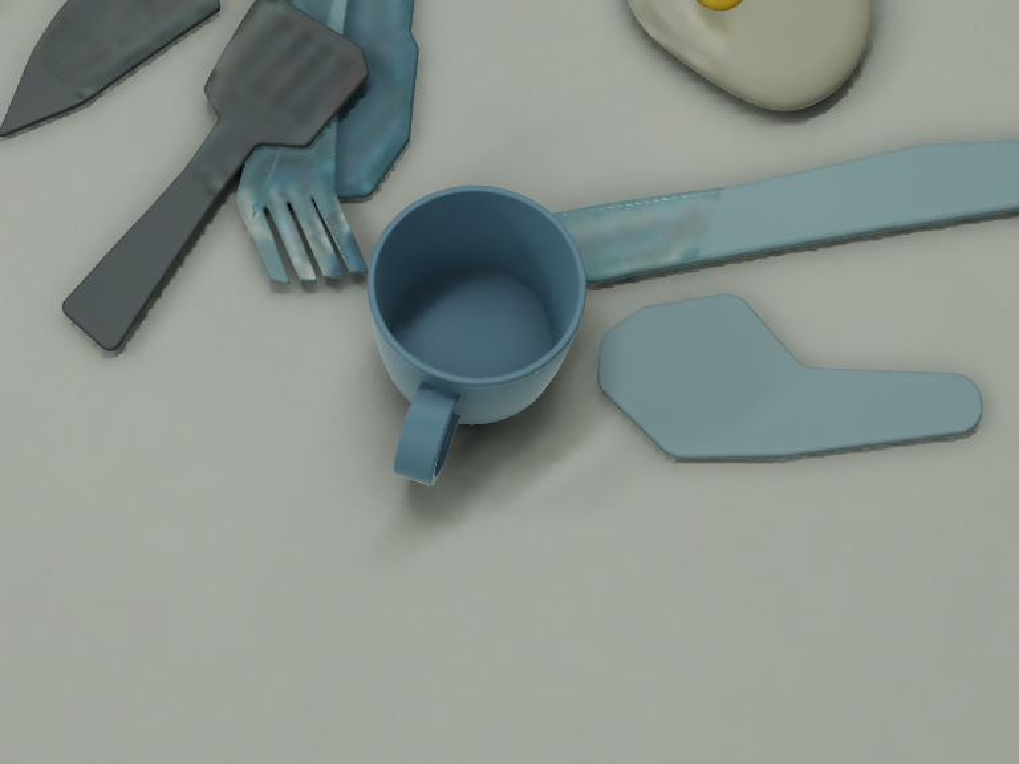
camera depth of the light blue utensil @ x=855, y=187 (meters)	0.845
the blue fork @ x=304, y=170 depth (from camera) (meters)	0.837
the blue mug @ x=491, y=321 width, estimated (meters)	0.053
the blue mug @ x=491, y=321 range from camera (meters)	0.825
